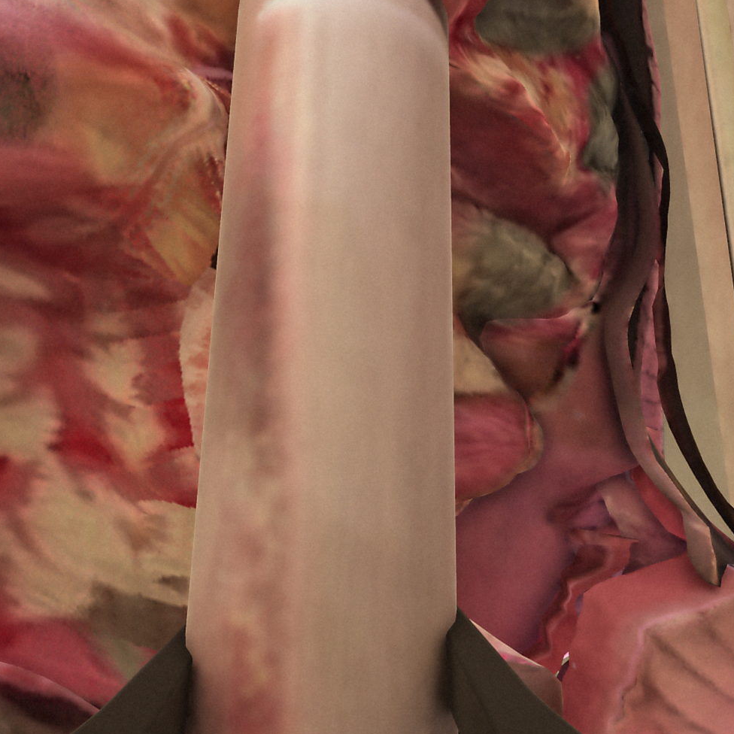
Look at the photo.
| the point at (201, 101) observed depth | 14.5 centimeters |
| deeper of the point at (110, 402) and the point at (503, 268) | the point at (503, 268) |
| sensor-to-point at (413, 439) distance | 8.8 centimeters |
| the point at (119, 420) depth value | 16.0 centimeters |
